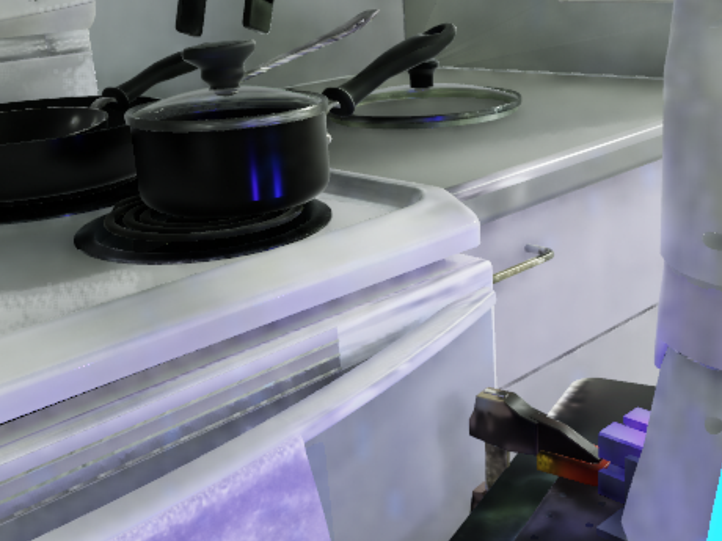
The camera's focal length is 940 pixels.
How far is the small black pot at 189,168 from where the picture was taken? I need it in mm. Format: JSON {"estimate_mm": 639}
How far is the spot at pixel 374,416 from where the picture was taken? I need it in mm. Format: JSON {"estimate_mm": 633}
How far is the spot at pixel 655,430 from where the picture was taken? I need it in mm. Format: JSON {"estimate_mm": 424}
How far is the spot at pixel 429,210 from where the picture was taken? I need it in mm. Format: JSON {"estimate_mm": 677}
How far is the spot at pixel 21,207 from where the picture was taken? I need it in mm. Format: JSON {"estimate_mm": 925}
